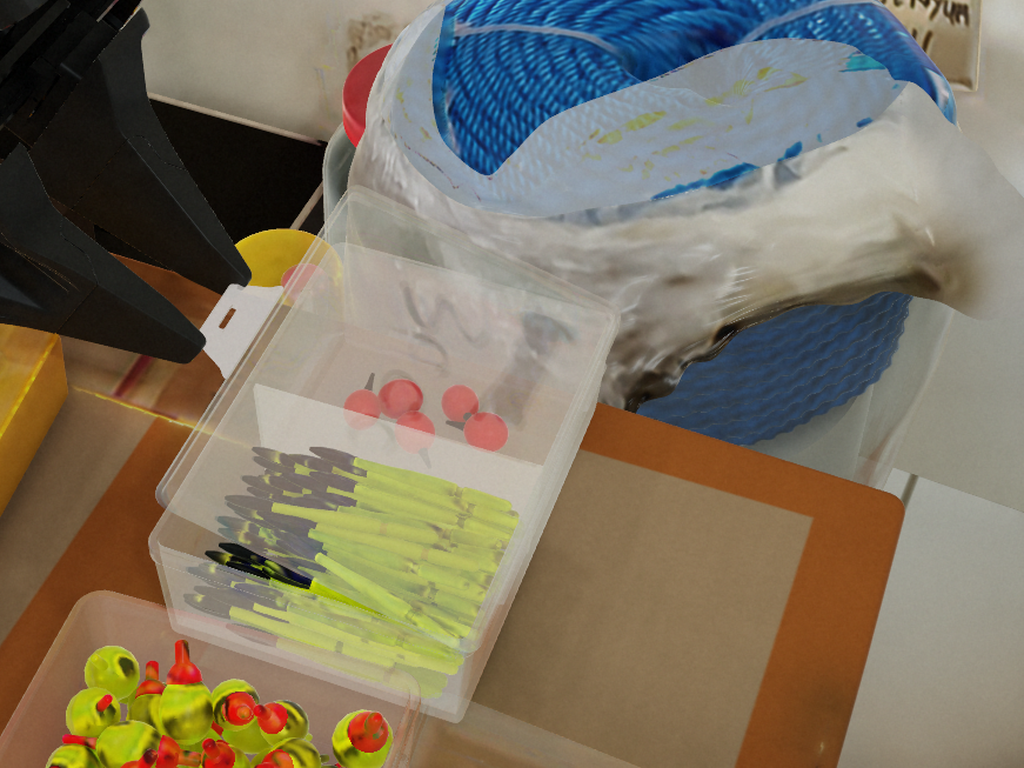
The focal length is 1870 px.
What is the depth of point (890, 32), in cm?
71.0
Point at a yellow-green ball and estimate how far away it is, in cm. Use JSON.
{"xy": [193, 710], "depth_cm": 45.6}
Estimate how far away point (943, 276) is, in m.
0.645
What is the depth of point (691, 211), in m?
0.622
